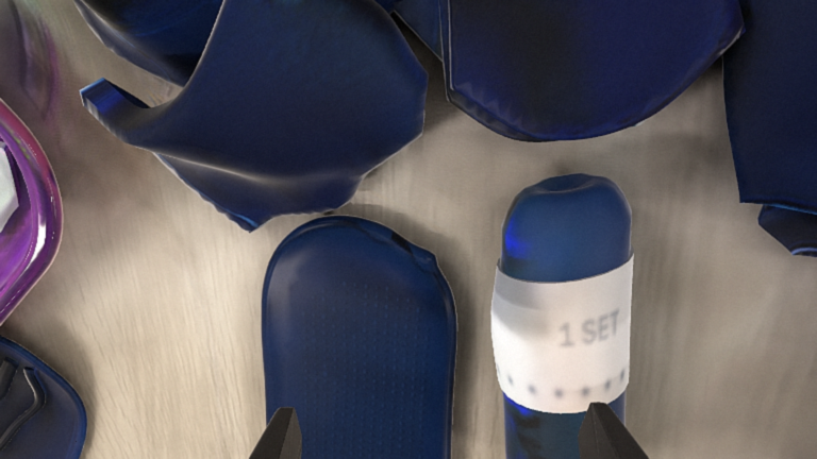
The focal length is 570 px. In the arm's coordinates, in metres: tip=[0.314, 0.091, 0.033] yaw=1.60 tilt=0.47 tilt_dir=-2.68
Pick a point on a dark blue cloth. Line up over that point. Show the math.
Dark blue cloth: pixel (326, 109)
Going straight down, the gripper lands at: (486, 237)
Error right in the image: about -0.047 m
Error up in the image: about 0.053 m
Image right, in the arm's axes = (cos(yaw), sin(yaw)) = (cos(1.60), sin(1.60)) = (-0.029, 1.000)
Image up, in the arm's axes = (-sin(yaw), cos(yaw)) = (-1.000, -0.029)
Move = error right * image right + error up * image up = -0.047 * (-0.029, 1.000) + 0.053 * (-1.000, -0.029) = (-0.052, -0.049) m
Target = tip + move = (0.314, 0.091) + (-0.052, -0.049) = (0.262, 0.042) m
Distance to move = sqrt((-0.052)^2 + (-0.049)^2) = 0.071 m
Already lined up (within 0.02 m)? 0.071 >= 0.02, so no
